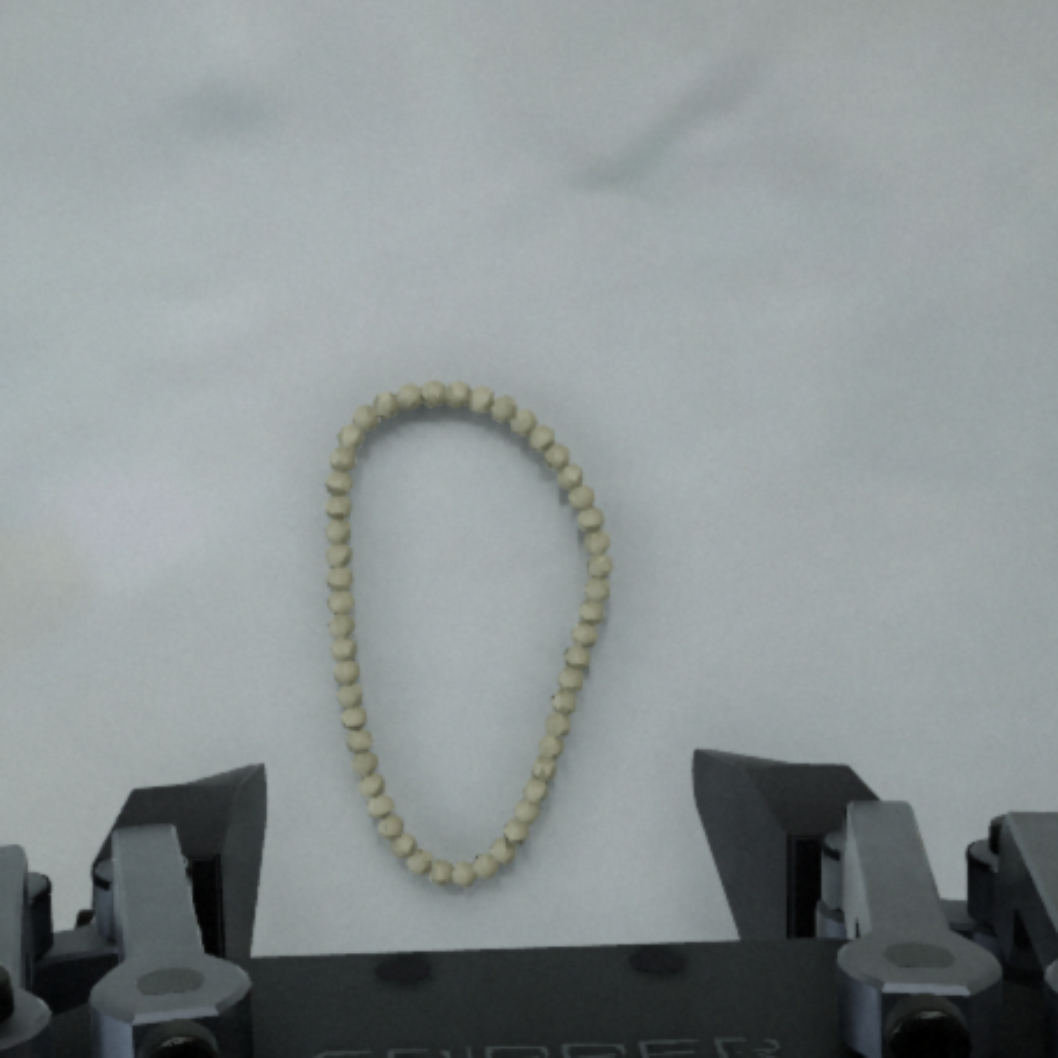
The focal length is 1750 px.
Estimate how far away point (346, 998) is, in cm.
13.3
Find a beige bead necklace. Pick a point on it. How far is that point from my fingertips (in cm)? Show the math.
Where the fingertips would meet: pixel (478, 766), depth ~ 23.4 cm
Beige bead necklace: pixel (404, 848), depth ~ 25.6 cm
Ahead = object depth - fingertip depth = 25.6 - 23.4 = 2.2 cm
Right of the fingertips ~ -1.0 cm
Down from the fingertips ~ 1.5 cm
Total distance = sqrt(ahead**2 + right**2 + down**2) = sqrt(2.2**2 + (-1.0)**2 + 1.5**2) = 2.8 cm
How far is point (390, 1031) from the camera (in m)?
0.127
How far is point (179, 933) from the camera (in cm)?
13.0
